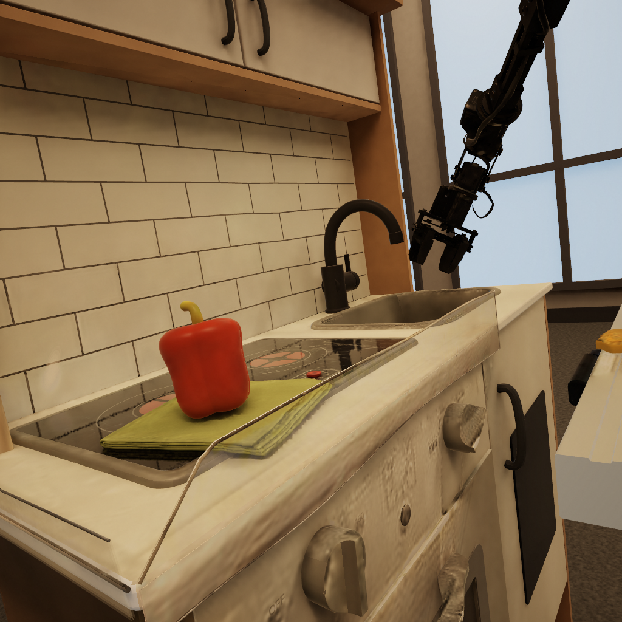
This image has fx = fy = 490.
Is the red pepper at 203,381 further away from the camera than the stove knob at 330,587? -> yes
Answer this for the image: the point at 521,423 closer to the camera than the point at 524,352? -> yes
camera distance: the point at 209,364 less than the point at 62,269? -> yes
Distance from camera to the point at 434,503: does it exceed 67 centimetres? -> no
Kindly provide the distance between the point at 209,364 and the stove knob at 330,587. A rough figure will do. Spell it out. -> thirteen centimetres
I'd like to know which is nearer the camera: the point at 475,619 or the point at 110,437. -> the point at 110,437
